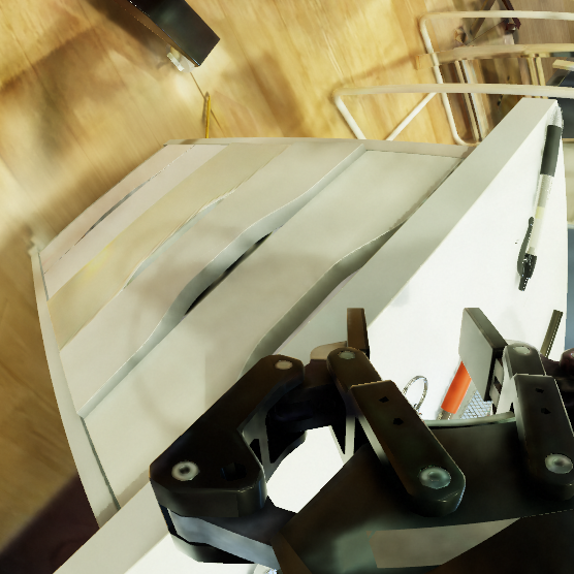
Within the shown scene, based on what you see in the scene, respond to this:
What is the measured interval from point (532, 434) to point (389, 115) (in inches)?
48.35

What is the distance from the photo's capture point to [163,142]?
2.645ft

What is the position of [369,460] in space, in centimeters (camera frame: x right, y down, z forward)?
(1.7, 3.8, 8.4)

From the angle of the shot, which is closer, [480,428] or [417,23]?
[480,428]

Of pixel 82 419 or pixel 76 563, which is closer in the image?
pixel 76 563

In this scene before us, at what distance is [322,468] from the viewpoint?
199 millimetres

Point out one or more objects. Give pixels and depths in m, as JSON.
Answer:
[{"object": "lowest desk drawer", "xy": [67, 235], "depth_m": 0.660}, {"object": "black pen", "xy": [529, 264], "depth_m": 0.267}]

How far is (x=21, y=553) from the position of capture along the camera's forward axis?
82.7 cm

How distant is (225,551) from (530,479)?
65mm

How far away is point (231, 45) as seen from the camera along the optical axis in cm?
81.3

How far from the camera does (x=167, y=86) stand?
768mm

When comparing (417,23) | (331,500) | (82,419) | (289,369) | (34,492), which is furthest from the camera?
(417,23)

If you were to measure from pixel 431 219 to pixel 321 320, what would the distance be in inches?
3.34

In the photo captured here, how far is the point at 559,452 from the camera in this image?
0.219 feet

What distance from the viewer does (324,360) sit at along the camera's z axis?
0.130 m

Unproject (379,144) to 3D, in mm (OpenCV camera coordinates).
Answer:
(83, -130, 358)

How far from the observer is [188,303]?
1.064 feet

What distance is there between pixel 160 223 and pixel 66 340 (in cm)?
16.4
